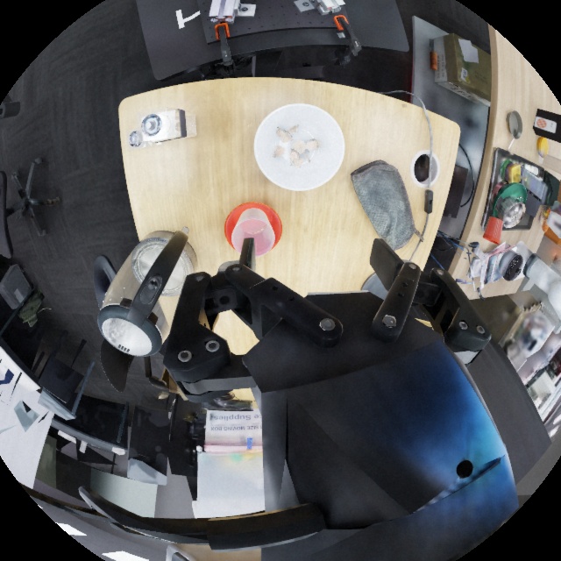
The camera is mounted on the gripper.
Estimate the distance between the camera and the grey cloth at x=377, y=200. I need it in millimeters. Answer in a sentence.
Relative to the camera, the grey cloth at x=377, y=200 sits at a depth of 436 millimetres.
i need the depth for the cardboard box at x=441, y=79
I need it in millimeters. Answer in a sentence.
Looking through the camera, the cardboard box at x=441, y=79 is about 679 millimetres away.
Seen from the camera, which is farther off, the white bowl at x=281, y=169 or the clear glass electric kettle at x=152, y=298? Answer in a sentence.
For the white bowl at x=281, y=169 versus the clear glass electric kettle at x=152, y=298, the deeper object is the white bowl.
Which one is closer to the lens, the pink cup at x=246, y=228 or the office chair at x=35, y=201, in this image? Answer in a sentence.
Looking at the pink cup at x=246, y=228 and the office chair at x=35, y=201, the camera sits closer to the pink cup.
Depth of the point at x=115, y=203 from the viewer? I need it in millimeters. Answer in a sentence.
The range from the camera to the point at x=115, y=203 is 1081 millimetres.
I'd like to know which is nearer the camera: the point at x=111, y=132 or the point at x=84, y=209. Answer in a sentence.
When the point at x=111, y=132 and the point at x=84, y=209 are compared by distance to the camera, the closer is the point at x=111, y=132.
Depth of the point at x=352, y=112 from the viewer? I need it in millimeters. Answer in a sentence.
The camera's distance to the point at x=352, y=112 comes out to 339 millimetres.
how far away is the point at x=115, y=106 from the camera in this shot
I need it in millimeters. Answer in a sentence.
The point at x=115, y=106 is at a depth of 744 millimetres.
